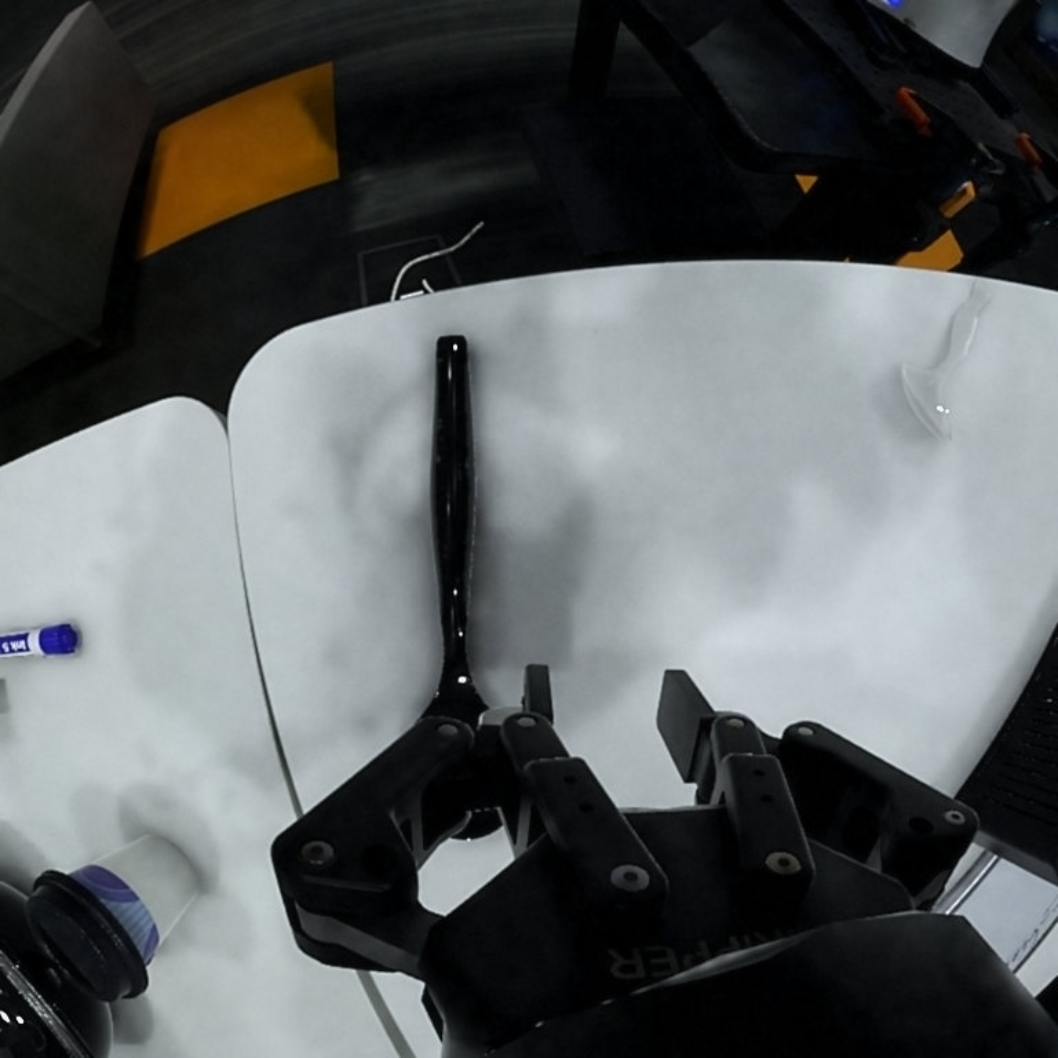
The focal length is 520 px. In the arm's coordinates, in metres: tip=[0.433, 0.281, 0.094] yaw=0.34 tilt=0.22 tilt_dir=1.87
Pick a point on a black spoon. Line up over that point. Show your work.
Black spoon: pixel (453, 510)
Going straight down, the gripper lands at: (571, 652)
Offset right in the picture ≈ -0.061 m
Offset up in the picture ≈ 0.065 m
Picture right, in the arm's axes = (cos(yaw), sin(yaw)) = (cos(0.34), sin(0.34)) = (0.943, 0.333)
Picture up, in the arm's axes = (-sin(yaw), cos(yaw)) = (-0.333, 0.943)
Move = offset right × picture right + offset up × picture up = -0.061 × (0.943, 0.333) + 0.065 × (-0.333, 0.943) = (-0.079, 0.041) m
New position = tip + move = (0.433, 0.281) + (-0.079, 0.041) = (0.354, 0.322) m
Distance to move = √((-0.079)² + 0.041²) = 0.089 m
Lined up to begin with (within 0.02 m)? 0.089 ≥ 0.02, so no
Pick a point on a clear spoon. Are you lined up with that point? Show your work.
Clear spoon: pixel (966, 321)
Going straight down, the gripper lands at: (571, 652)
Offset right in the picture ≈ 0.293 m
Offset up in the picture ≈ 0.239 m
Picture right, in the arm's axes = (cos(yaw), sin(yaw)) = (cos(0.34), sin(0.34)) = (0.943, 0.333)
Picture up, in the arm's axes = (-sin(yaw), cos(yaw)) = (-0.333, 0.943)
Move = offset right × picture right + offset up × picture up = 0.293 × (0.943, 0.333) + 0.239 × (-0.333, 0.943) = (0.197, 0.323) m
New position = tip + move = (0.433, 0.281) + (0.197, 0.323) = (0.630, 0.604) m
Distance to move = √(0.197² + 0.323²) = 0.378 m
Lined up (within 0.02 m)? 0.378 ≥ 0.02, so no
